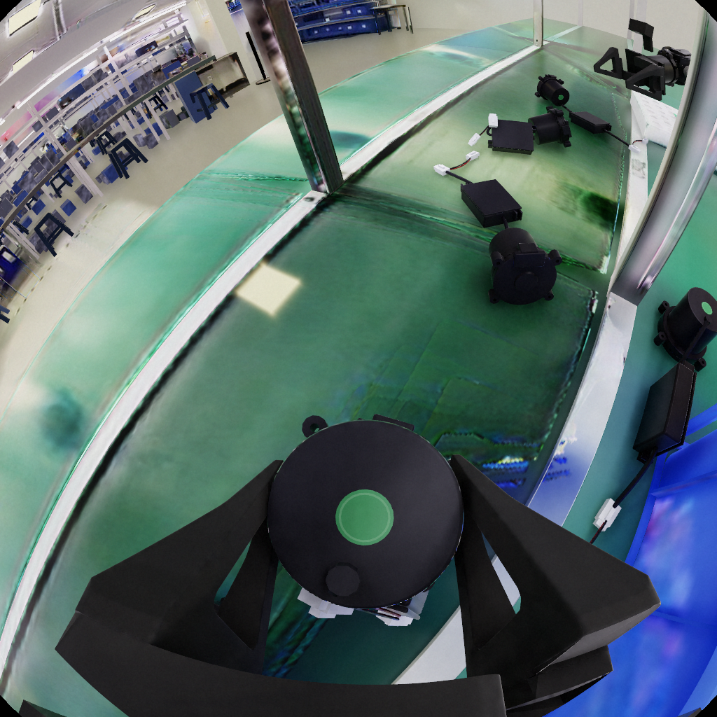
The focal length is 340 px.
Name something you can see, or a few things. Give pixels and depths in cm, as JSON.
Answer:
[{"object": "black cylindrical component", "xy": [374, 544], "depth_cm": 8.1}]

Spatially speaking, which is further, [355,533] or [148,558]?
[355,533]

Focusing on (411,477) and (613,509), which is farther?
(613,509)

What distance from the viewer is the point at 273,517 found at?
0.277 feet

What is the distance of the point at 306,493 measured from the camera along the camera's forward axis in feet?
0.284

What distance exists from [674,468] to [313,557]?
1.026 feet

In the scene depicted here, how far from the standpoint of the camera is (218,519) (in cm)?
6.8

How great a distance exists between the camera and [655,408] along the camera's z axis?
0.715 ft

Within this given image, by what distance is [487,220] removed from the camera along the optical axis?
386 mm

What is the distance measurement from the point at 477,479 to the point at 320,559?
48 millimetres

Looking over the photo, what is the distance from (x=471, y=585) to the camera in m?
0.079

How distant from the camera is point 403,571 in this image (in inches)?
3.06

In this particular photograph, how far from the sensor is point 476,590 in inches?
3.06

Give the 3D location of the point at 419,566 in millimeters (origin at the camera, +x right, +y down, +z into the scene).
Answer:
(16, 56, 78)

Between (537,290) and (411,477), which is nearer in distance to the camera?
(411,477)

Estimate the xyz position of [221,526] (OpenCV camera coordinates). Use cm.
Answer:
(-3.1, 3.8, 6.5)

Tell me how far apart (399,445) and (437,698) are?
66mm

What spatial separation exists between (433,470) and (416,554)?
0.024 metres
